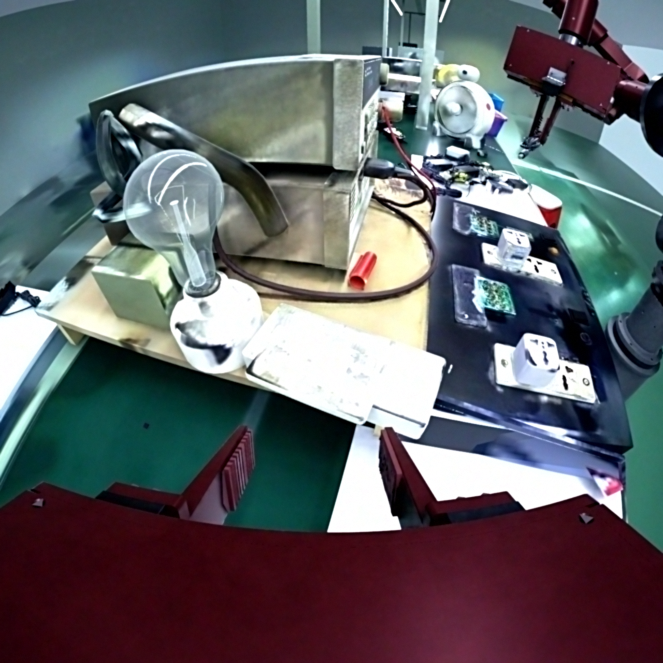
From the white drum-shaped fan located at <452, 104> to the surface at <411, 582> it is 129 cm.
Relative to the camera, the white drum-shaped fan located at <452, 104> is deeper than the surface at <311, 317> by 64 cm.
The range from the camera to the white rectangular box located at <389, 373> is 24 cm.
